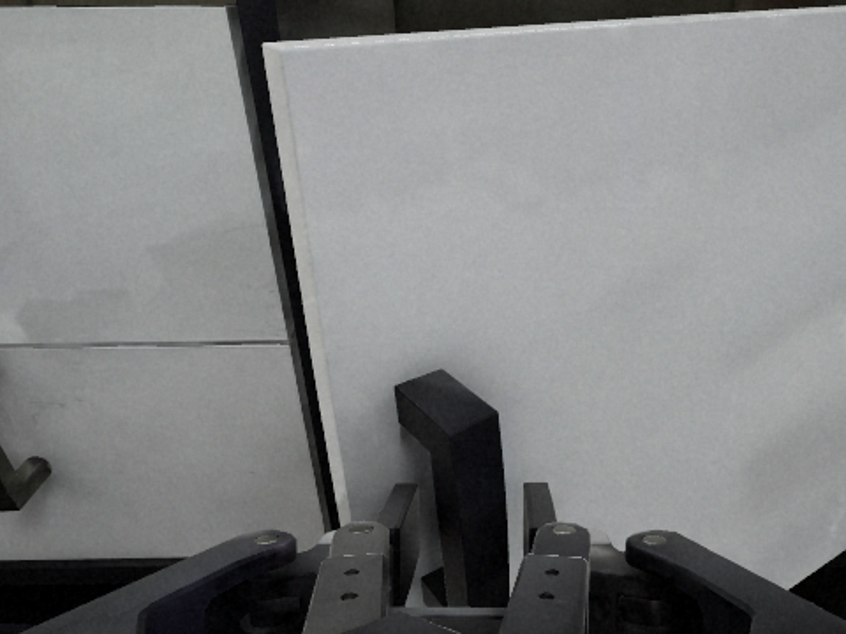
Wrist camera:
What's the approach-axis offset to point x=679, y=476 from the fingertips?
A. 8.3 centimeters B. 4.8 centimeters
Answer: A. 8.3 centimeters
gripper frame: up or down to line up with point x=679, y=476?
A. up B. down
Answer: B. down
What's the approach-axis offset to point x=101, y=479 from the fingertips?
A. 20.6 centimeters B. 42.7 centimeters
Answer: A. 20.6 centimeters
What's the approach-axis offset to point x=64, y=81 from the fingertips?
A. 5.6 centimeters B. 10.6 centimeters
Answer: B. 10.6 centimeters
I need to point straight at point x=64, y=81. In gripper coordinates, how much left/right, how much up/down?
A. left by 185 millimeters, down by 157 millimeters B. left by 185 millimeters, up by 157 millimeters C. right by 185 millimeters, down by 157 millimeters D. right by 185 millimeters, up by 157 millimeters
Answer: B. left by 185 millimeters, up by 157 millimeters
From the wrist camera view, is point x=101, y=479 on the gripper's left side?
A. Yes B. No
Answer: A. Yes
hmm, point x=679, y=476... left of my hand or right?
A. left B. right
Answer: B. right
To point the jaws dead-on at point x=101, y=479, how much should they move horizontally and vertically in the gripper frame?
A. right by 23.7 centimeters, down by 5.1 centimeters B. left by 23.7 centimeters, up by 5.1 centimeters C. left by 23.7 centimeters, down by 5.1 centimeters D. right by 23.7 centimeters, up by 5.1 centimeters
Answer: C. left by 23.7 centimeters, down by 5.1 centimeters
